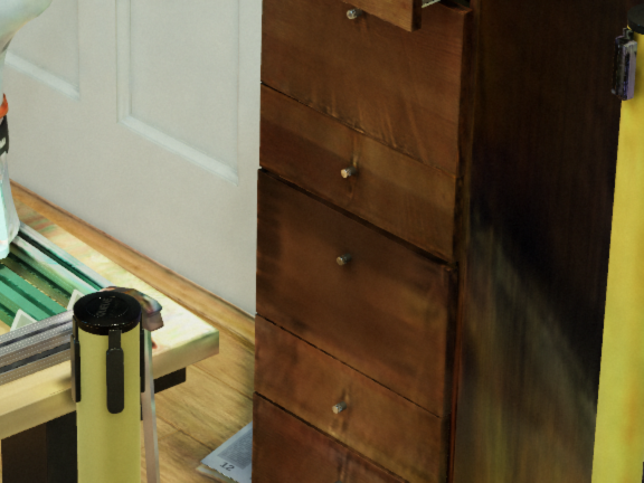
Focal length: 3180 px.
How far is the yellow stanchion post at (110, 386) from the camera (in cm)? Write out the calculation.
Real size ≈ 7.3 cm
Opposite edges: (71, 386), (145, 386)
Size in pixels = 145 − 71 = 74 px
Distance from the camera = focal length × real size ÷ size in pixels = 3180 × 7.3 ÷ 74 = 313.7 cm
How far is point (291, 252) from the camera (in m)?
4.186
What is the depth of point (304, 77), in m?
4.045
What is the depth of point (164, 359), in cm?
354.1
